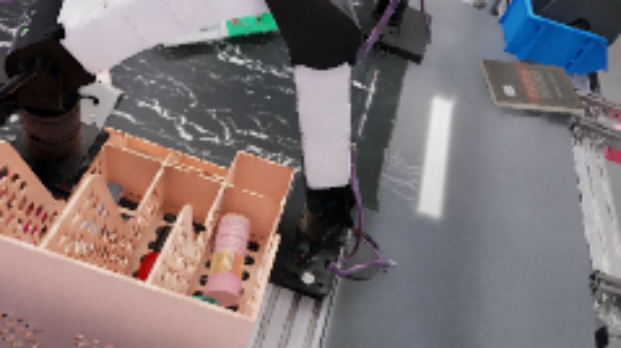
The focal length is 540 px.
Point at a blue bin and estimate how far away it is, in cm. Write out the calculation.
Location: (554, 50)
Edges: (506, 10), (607, 71)
Apparent size = √((607 - 506)² + (71 - 10)²) = 118 px
True size ≈ 28.2 cm
Depth = focal length × true size / apparent size = 540 × 28.2 / 118 = 129.1 cm
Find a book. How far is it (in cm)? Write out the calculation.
Location: (523, 89)
Edges: (486, 82), (576, 91)
Apparent size = √((576 - 486)² + (91 - 82)²) = 90 px
True size ≈ 20.3 cm
Depth = focal length × true size / apparent size = 540 × 20.3 / 90 = 121.8 cm
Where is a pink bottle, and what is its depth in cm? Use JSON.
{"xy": [227, 240], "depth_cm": 69.4}
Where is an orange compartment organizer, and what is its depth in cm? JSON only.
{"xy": [97, 312], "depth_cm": 43.7}
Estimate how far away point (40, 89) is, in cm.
47.2
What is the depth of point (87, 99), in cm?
64.3
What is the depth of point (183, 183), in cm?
71.3
